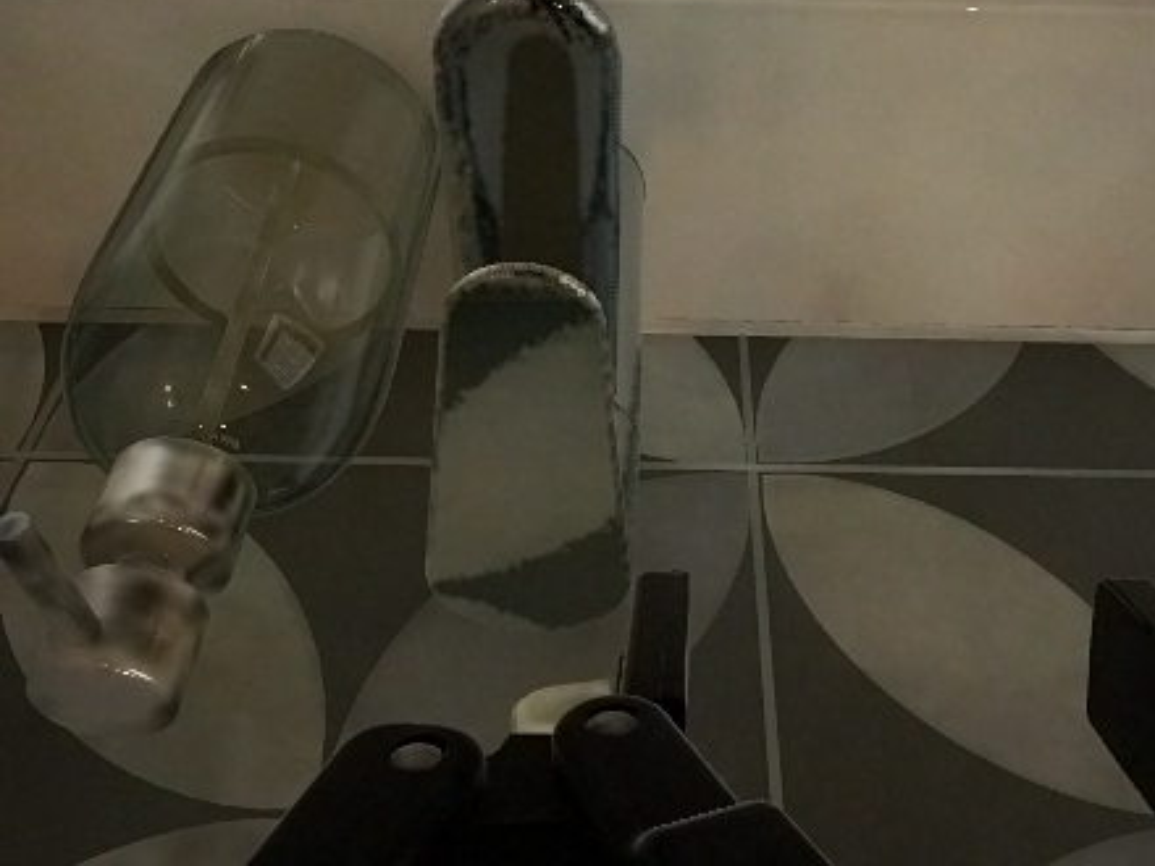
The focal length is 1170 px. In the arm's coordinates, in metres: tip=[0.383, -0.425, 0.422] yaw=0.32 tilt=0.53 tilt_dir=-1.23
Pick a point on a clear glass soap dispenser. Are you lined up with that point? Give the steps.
Clear glass soap dispenser: pixel (292, 153)
Where the gripper would land: above the picture
Gap right in the picture ≈ -0.121 m
Gap up in the picture ≈ -0.022 m
Picture right, in the arm's axes = (cos(yaw), sin(yaw)) = (cos(0.32), sin(0.32)) = (0.949, 0.315)
Picture up, in the arm's axes = (-sin(yaw), cos(yaw)) = (-0.315, 0.949)
Move = gap right * picture right + gap up * picture up = -0.121 * (0.949, 0.315) + (-0.022) * (-0.315, 0.949) = (-0.108, -0.059) m
New position = tip + move = (0.383, -0.425) + (-0.108, -0.059) = (0.275, -0.484) m
Distance to move = sqrt((-0.108)^2 + (-0.059)^2) = 0.123 m
Lined up (within 0.02 m)? 0.123 >= 0.02, so no
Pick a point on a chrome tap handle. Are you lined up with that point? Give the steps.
Chrome tap handle: pixel (526, 562)
Where the gripper would land: above the picture
Gap right in the picture ≈ -0.060 m
Gap up in the picture ≈ -0.070 m
Picture right, in the arm's axes = (cos(yaw), sin(yaw)) = (cos(0.32), sin(0.32)) = (0.949, 0.315)
Picture up, in the arm's axes = (-sin(yaw), cos(yaw)) = (-0.315, 0.949)
Move = gap right * picture right + gap up * picture up = -0.060 * (0.949, 0.315) + (-0.070) * (-0.315, 0.949) = (-0.035, -0.085) m
New position = tip + move = (0.383, -0.425) + (-0.035, -0.085) = (0.348, -0.510) m
Distance to move = sqrt((-0.035)^2 + (-0.085)^2) = 0.092 m
Lined up (within 0.02 m)? 0.092 >= 0.02, so no
